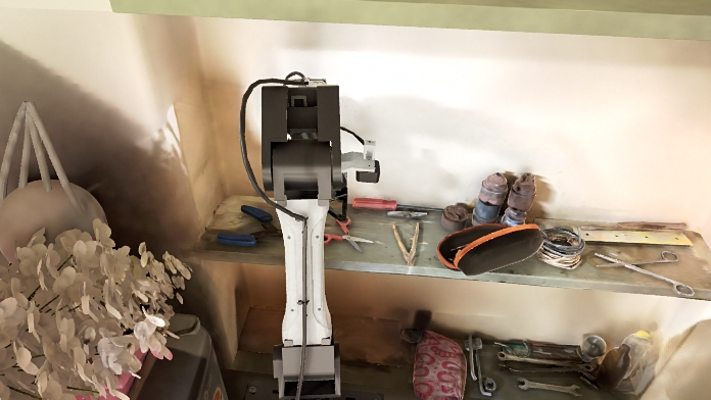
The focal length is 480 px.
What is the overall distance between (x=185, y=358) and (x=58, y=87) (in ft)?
1.65

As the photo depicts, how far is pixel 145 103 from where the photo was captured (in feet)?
2.56

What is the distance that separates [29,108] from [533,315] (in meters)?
1.20

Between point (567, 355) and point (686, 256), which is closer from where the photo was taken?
point (686, 256)

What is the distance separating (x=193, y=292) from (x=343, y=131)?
19.50 inches

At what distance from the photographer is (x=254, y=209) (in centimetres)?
105.6

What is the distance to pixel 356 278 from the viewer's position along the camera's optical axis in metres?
1.25

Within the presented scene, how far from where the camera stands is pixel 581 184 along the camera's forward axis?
1.01 meters

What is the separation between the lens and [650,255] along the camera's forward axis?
0.99m

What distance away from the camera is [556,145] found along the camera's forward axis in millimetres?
964

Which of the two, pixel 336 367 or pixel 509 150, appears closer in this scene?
pixel 336 367

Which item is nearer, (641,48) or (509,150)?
(641,48)

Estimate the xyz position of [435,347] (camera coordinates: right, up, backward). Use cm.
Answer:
(21.3, -39.3, -128.3)

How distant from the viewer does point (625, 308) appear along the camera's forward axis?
3.988ft

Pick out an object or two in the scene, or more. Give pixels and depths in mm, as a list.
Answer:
- red scissors [352, 239]: 1004 mm
- red handled screwdriver [392, 205]: 1068 mm

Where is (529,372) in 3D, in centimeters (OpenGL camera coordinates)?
(46.1, -45.9, -127.9)

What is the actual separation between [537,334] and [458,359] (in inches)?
9.32

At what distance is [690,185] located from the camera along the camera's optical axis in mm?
991
